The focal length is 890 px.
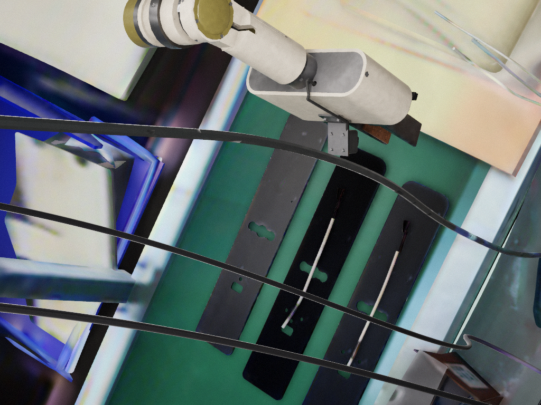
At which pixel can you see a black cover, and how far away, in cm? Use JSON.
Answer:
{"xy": [418, 233], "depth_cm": 118.2}

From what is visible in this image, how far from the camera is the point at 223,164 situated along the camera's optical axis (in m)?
1.360

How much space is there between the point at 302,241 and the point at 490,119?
316mm

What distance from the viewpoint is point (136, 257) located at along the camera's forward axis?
1.441m

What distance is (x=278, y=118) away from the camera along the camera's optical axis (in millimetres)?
1324

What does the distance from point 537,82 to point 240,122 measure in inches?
17.99

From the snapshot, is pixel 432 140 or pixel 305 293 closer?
pixel 305 293

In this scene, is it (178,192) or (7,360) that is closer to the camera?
(178,192)

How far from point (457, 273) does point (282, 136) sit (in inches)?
13.28

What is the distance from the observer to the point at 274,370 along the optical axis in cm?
126.1

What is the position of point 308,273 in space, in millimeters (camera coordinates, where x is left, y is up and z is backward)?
(-54, -101, -1256)

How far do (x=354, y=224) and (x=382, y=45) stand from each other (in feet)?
0.817

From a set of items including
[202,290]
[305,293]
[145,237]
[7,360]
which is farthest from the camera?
[7,360]

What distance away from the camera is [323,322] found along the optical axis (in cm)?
123.9

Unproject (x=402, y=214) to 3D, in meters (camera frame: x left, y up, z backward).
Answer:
(-0.179, -0.016, -1.196)

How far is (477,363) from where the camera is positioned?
3.740 ft

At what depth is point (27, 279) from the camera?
119.0 centimetres

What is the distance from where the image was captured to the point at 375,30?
121.7 centimetres

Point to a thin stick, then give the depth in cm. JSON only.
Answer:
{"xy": [339, 195], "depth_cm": 124.2}
